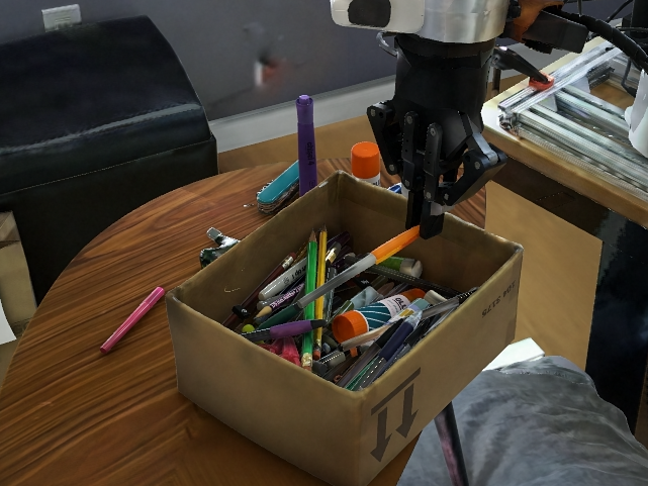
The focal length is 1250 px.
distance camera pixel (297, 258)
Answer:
approx. 1.14 metres
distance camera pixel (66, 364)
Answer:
approx. 1.12 metres
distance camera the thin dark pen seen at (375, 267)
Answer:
approx. 1.14 metres
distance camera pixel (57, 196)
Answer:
approx. 2.39 metres
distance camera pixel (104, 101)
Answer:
approx. 2.45 metres
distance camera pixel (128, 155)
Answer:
approx. 2.41 metres
